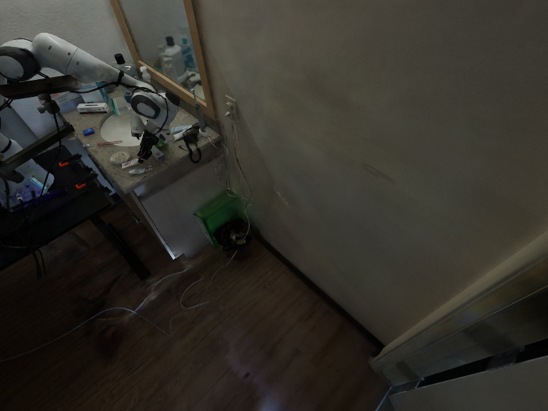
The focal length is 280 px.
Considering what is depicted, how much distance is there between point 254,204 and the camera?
1.73 m

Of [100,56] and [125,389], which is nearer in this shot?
[125,389]

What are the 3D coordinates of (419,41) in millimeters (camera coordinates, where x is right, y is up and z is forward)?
(306, 345, 582)

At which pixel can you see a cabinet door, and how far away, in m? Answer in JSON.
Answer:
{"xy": [134, 199], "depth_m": 1.357}

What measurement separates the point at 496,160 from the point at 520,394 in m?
0.57

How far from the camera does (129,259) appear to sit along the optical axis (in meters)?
1.91

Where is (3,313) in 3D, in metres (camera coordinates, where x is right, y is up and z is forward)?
(-1.711, -0.685, 1.753)

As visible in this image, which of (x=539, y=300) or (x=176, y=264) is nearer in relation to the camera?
(x=539, y=300)

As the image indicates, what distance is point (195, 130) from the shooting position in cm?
151.0

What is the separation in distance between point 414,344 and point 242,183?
117.1 centimetres

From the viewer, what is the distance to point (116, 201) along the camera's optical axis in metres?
2.30

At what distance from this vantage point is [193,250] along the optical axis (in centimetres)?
195.6

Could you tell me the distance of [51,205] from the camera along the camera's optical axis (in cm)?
127.0

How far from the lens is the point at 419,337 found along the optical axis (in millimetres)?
1013

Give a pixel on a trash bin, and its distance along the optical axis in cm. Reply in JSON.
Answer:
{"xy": [229, 235], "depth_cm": 188.5}

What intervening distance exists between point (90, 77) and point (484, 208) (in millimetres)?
1330

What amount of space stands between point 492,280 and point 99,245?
2289 millimetres

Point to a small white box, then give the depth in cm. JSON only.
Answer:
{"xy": [100, 107], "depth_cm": 158.8}

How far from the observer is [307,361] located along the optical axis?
1.57m

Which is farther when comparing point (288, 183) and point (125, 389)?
point (125, 389)
